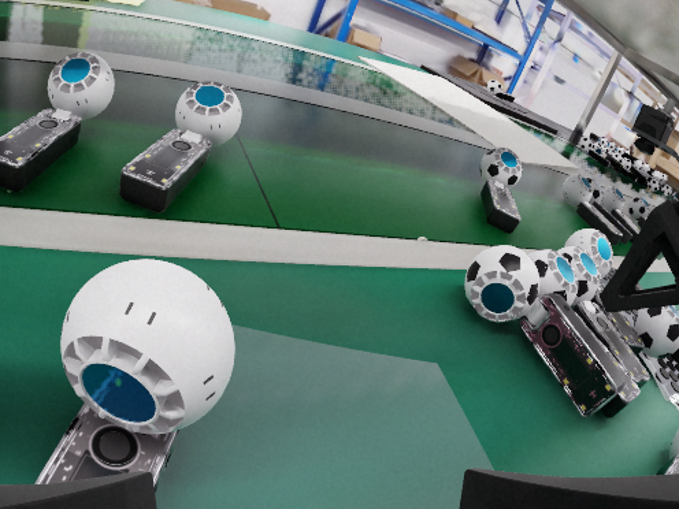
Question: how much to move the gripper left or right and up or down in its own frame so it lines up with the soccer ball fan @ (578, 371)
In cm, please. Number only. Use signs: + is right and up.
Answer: [22.1, -4.5]

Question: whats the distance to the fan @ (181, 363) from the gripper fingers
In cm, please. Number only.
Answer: 6.4

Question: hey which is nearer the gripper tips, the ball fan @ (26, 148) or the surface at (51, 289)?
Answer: surface at (51, 289)

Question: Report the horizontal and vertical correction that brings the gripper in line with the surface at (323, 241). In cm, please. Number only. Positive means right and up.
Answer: [2.0, 6.1]

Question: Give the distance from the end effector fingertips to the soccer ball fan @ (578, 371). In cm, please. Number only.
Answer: 31.0

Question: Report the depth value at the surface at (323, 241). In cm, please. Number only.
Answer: 37.8

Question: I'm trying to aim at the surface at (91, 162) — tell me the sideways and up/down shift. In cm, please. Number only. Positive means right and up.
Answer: [-18.5, 13.0]

